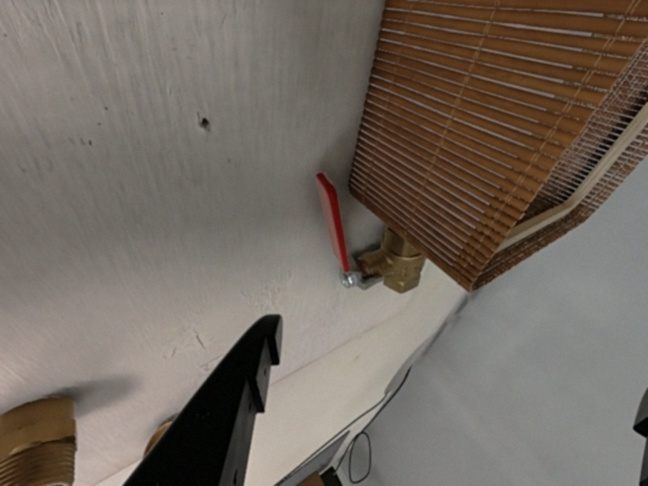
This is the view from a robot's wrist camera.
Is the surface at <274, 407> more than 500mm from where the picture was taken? no
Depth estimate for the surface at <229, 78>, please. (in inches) 3.0in
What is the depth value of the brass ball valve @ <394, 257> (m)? 0.158m
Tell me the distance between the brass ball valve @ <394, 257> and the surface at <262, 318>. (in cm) 11.0cm
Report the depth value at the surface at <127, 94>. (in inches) 2.6in
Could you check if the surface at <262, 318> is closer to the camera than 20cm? yes
